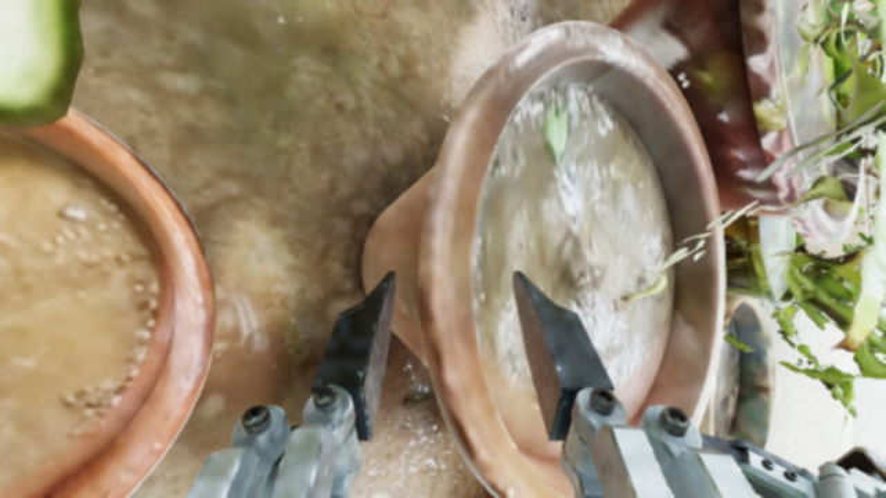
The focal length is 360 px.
How far away does the spot at (587, 64) sit from the point where this was shot? -> approximately 18.9 cm
Relative to the gripper's current aim, how far over and up or down is the spot at (587, 64)? -> 7.2 cm right, 6.8 cm up
Suppose you drive the end effector forward by 7 cm. Would you still come up short of the spot at (505, 245)? True or false? -> false
Along the approach axis only, how far from the fingertips to the spot at (564, 274)? -> approximately 5.4 cm
Where does the spot at (564, 274) sit laterally compared with the fingertips? -> 6.4 cm right
